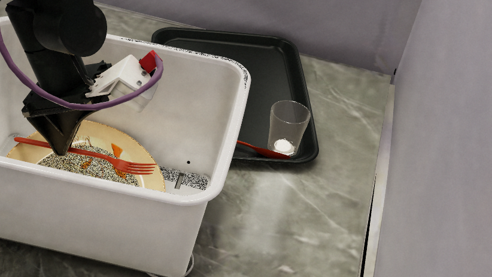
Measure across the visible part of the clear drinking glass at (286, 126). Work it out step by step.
Actual size ≈ 5.0 cm
Opposite edges: (270, 122), (303, 132)
Apparent size = √((303 − 270)² + (132 − 122)²) = 34 px
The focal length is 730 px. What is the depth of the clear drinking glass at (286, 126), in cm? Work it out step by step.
Distance from the camera = focal length × actual size ÷ apparent size = 730 × 5.0 ÷ 34 = 107.4 cm
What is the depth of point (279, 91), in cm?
117.8
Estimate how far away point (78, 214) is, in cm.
78.8
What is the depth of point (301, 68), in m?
1.211
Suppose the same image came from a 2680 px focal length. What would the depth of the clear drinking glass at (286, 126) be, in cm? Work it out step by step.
Distance from the camera = focal length × actual size ÷ apparent size = 2680 × 5.0 ÷ 34 = 394.1 cm
